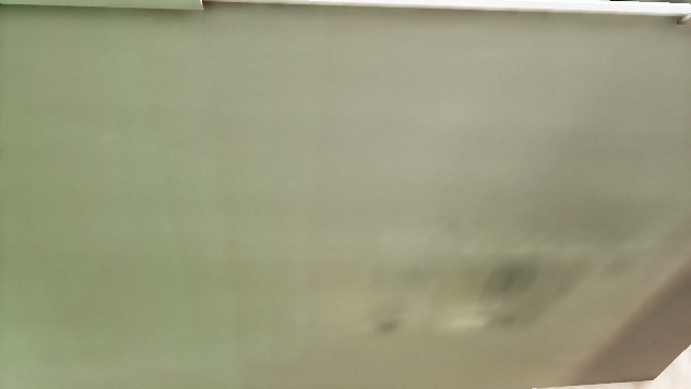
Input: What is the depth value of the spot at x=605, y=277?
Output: 0.285m
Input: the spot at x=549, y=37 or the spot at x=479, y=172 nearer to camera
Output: The spot at x=549, y=37
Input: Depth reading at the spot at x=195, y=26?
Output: 0.163m
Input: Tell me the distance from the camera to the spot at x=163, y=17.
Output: 0.160m
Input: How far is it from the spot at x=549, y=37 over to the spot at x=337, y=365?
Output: 0.220m
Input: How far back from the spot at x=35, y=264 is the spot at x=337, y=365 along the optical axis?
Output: 0.092m
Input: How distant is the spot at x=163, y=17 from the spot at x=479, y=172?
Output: 0.129m
